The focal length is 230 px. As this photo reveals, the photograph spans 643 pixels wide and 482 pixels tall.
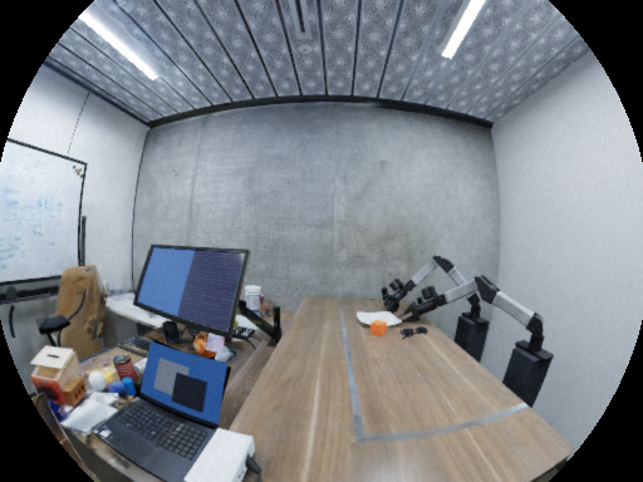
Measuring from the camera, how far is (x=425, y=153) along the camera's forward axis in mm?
1571

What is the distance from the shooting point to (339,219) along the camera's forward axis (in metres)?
1.609

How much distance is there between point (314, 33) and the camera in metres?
0.891

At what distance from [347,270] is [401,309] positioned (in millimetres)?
475

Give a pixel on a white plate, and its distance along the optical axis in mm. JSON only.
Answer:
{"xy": [387, 315], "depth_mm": 1165}

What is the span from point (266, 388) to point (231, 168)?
1.616 meters

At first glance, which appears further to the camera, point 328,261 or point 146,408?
point 328,261

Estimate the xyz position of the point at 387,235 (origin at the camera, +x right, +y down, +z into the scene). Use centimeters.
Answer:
(47.2, -4.0, 158.7)

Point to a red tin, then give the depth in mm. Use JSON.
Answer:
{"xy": [122, 367], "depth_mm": 469}

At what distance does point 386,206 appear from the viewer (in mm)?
1589

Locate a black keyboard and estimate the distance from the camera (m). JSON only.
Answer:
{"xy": [141, 350], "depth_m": 0.683}

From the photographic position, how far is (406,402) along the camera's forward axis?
0.453 metres

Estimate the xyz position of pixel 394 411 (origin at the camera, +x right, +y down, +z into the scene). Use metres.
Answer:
(0.177, 0.411, 0.423)

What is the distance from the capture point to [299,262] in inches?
63.95

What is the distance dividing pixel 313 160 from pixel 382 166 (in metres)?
0.517

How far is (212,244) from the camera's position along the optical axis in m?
1.670

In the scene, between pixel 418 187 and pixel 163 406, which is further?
pixel 418 187

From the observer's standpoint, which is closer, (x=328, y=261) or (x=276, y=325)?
(x=276, y=325)

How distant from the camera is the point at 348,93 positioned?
149.6cm

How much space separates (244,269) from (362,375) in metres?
0.601

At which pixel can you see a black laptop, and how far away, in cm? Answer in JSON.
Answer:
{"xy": [182, 388], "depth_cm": 47.4}
